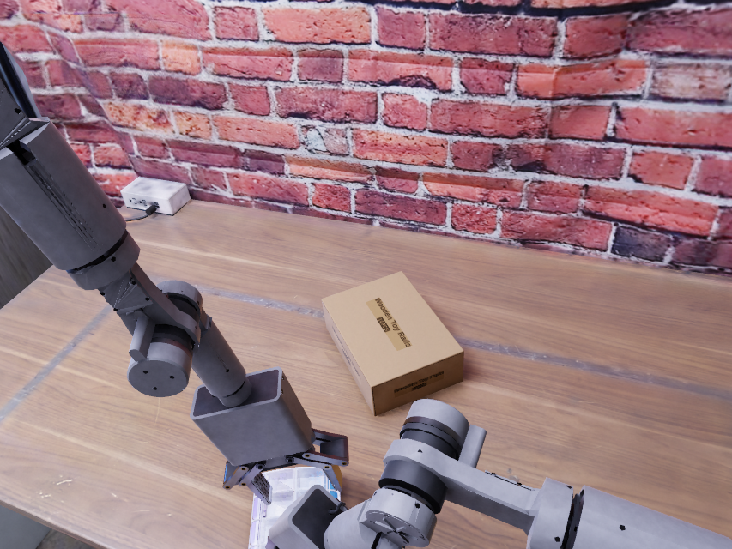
<question>Distance of the spot at column 178, row 151 relative to the small white box at column 166, row 202, in cm? Format: JSON</question>
<answer>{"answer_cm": 11.6}</answer>
<question>Now determine: the brown cardboard box at column 406, row 353 or the small white box at column 166, row 202, which is farther from the camera? Format: JSON</question>
<answer>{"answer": "small white box"}</answer>
<question>Is the spot at column 626, row 524 more than 50 centimetres from where the picture was taken? Format: JSON</question>
<answer>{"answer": false}</answer>
